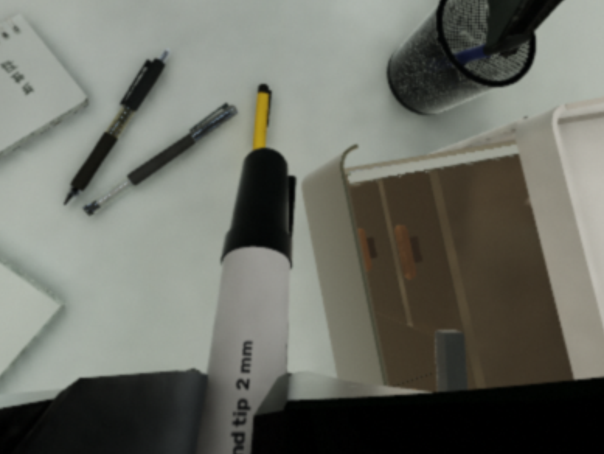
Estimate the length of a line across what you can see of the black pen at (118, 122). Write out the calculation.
Actual size: about 14.8 cm
Endpoints: (67, 205), (165, 48)
Size in the image = sqrt((165 - 67)^2 + (205 - 48)^2) = 185 px
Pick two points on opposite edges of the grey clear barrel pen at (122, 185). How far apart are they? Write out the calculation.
Actual size: about 9.9 cm
Endpoints: (85, 211), (193, 138)
Size in the image = sqrt((193 - 85)^2 + (211 - 138)^2) = 130 px
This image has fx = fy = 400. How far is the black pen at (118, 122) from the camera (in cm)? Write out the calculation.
Depth = focal length * actual size / size in the image = 400 * 14.8 / 185 = 32.0 cm
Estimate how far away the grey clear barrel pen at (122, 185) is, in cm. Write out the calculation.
Depth = focal length * actual size / size in the image = 400 * 9.9 / 130 = 30.5 cm
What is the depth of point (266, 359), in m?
0.072
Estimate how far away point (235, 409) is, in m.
0.066
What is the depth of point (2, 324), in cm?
27.2
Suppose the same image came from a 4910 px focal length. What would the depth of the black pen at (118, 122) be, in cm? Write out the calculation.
Depth = focal length * actual size / size in the image = 4910 * 14.8 / 185 = 392.8 cm
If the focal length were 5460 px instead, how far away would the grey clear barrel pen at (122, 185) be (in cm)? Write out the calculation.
Depth = focal length * actual size / size in the image = 5460 * 9.9 / 130 = 415.8 cm
